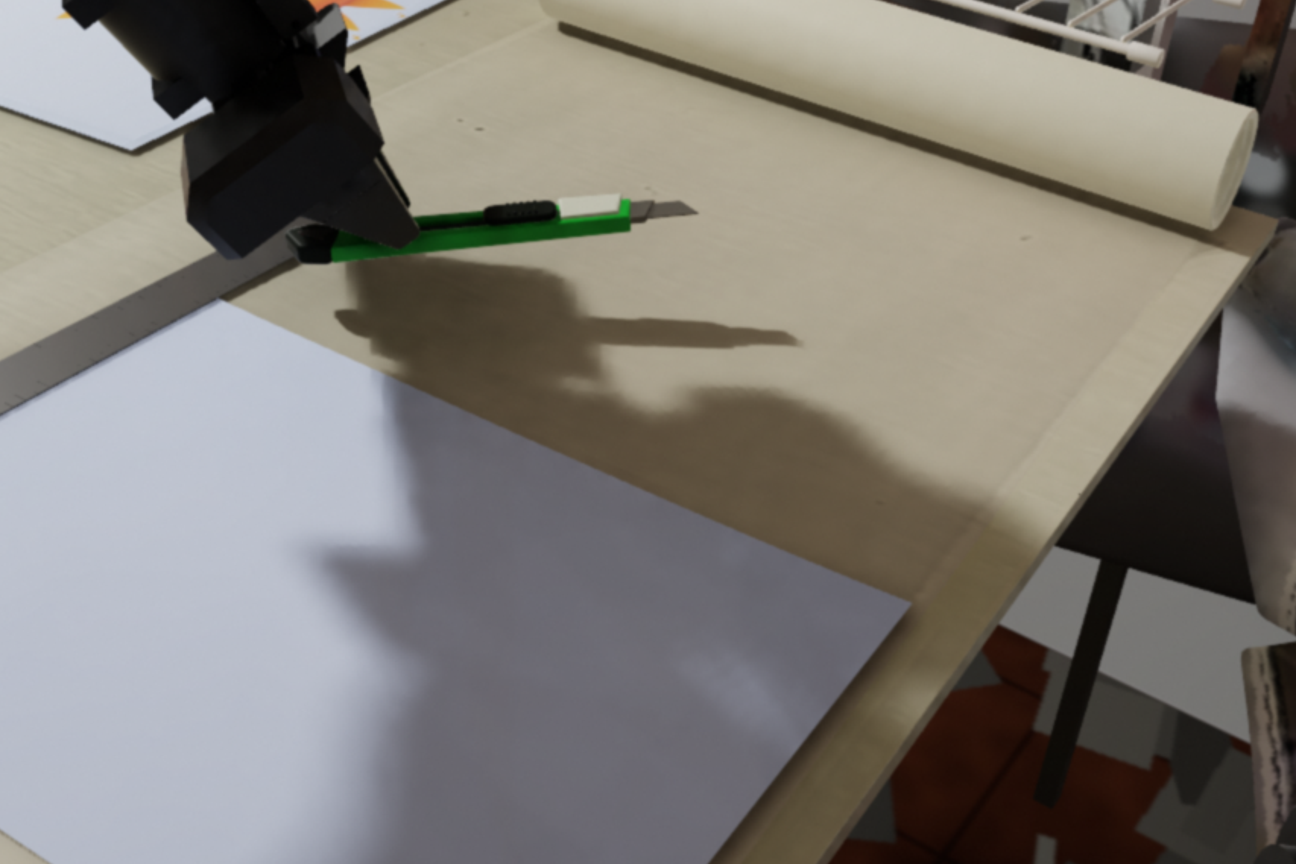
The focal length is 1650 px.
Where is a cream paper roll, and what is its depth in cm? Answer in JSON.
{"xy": [1149, 145], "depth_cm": 73.8}
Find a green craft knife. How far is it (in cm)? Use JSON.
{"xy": [433, 233], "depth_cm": 61.8}
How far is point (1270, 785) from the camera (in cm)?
78.5
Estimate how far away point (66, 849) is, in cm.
40.2
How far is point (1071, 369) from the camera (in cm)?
64.2
